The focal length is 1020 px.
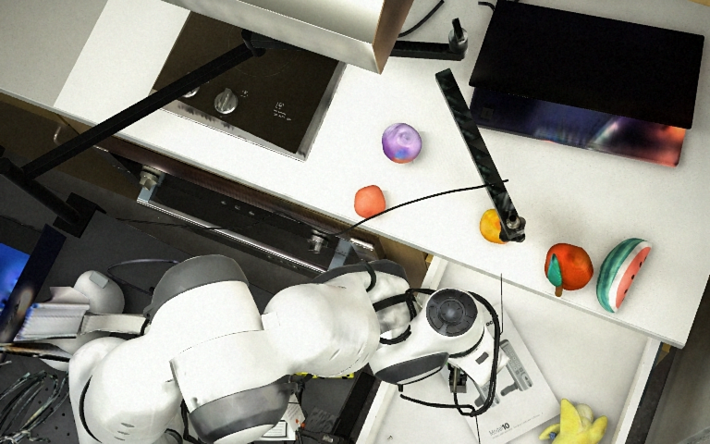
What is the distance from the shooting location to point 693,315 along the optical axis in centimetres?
158.4

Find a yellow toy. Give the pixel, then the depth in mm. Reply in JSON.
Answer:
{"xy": [578, 420], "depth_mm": 1664}

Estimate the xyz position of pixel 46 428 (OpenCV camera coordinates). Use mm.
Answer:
(-541, 363, 1799)

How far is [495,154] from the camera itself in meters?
1.701

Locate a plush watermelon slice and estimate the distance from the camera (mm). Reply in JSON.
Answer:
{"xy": [609, 274], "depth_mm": 1578}

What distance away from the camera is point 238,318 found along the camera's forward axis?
1.126 meters

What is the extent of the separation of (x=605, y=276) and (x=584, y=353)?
8.63 inches

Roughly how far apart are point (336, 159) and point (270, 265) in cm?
93.2

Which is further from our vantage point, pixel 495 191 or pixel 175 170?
pixel 175 170

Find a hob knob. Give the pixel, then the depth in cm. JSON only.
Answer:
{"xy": [224, 103], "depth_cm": 176.8}

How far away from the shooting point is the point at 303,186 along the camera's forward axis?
1731mm

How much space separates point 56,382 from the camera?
181.6 cm

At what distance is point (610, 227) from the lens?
5.384ft

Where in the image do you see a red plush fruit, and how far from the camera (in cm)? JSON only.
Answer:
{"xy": [562, 272], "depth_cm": 156.6}

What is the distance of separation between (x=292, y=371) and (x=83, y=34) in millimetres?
973

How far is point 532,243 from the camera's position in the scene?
5.415 feet

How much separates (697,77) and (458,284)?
1.738ft

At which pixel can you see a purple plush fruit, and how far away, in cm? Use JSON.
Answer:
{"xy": [407, 141], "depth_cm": 166.0}

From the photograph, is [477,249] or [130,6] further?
[130,6]

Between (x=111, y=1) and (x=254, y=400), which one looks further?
(x=111, y=1)

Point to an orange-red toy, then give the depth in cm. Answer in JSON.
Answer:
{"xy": [374, 200], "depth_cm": 165.8}

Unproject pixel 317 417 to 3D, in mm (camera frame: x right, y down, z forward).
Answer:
(-64, 335, 1754)

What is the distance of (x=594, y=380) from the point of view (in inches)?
68.27
